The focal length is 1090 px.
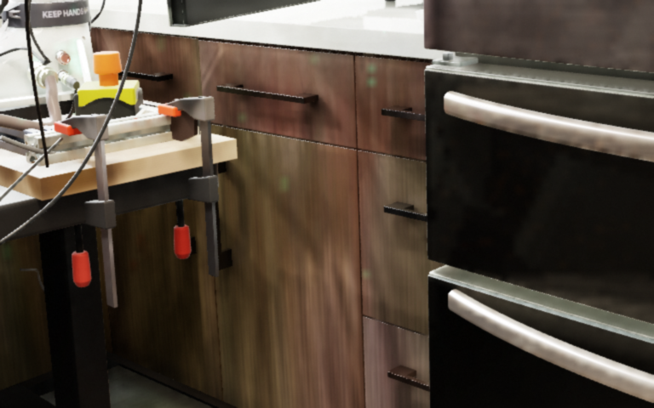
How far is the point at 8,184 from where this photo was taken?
144.0 cm

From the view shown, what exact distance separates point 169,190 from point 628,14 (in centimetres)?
72.3

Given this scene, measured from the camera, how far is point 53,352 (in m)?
1.892

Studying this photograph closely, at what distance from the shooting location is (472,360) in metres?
1.287

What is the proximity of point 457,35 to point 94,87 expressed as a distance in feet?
2.038

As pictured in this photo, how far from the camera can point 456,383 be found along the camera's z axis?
1.316 metres

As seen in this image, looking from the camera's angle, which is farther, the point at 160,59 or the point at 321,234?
the point at 160,59

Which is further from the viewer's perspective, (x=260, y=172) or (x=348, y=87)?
(x=260, y=172)

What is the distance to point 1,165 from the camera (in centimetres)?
144.5

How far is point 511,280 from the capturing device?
1214mm

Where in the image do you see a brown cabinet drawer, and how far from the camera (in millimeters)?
(308, 111), 1840 millimeters

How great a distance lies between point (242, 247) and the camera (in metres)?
2.046

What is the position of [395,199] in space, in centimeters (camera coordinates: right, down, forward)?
(10.9, -0.7, 174.6)

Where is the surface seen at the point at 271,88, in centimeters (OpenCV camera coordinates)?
(-9.6, -19.9, 189.2)

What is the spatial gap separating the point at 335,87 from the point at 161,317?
75.0 centimetres

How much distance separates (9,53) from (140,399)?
107.2 cm

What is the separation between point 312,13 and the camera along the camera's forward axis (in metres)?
1.955
